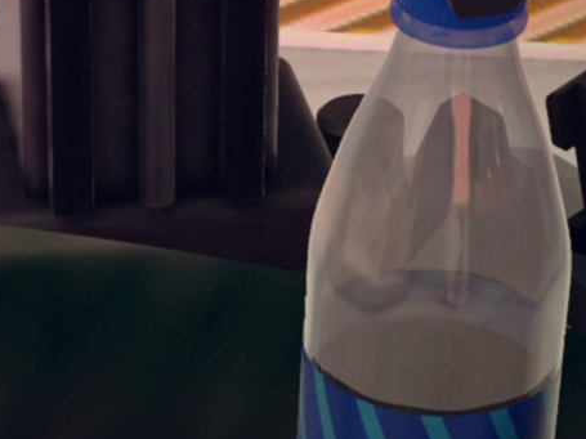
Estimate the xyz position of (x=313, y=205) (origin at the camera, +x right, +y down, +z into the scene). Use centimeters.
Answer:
(0.8, -0.6, 130.2)

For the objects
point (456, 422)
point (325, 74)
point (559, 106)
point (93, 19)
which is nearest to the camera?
point (456, 422)

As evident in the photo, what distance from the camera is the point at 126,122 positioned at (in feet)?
4.20

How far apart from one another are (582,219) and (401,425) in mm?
131

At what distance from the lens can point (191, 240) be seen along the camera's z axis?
129.6 cm

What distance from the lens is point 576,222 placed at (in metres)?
0.88

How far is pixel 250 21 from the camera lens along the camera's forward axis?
4.103 ft

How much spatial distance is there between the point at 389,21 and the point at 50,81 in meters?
0.80

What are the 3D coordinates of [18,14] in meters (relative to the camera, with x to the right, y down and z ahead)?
(-0.105, -0.079, 1.254)

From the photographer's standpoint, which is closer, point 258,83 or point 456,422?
point 456,422

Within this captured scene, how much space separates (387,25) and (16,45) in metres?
0.78

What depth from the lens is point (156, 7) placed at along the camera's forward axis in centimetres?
123.9

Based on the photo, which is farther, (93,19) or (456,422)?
(93,19)

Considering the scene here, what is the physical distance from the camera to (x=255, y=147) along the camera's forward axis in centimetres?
128.0

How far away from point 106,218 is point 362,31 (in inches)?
29.62

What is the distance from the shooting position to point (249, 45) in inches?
49.45

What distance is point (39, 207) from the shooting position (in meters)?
1.29
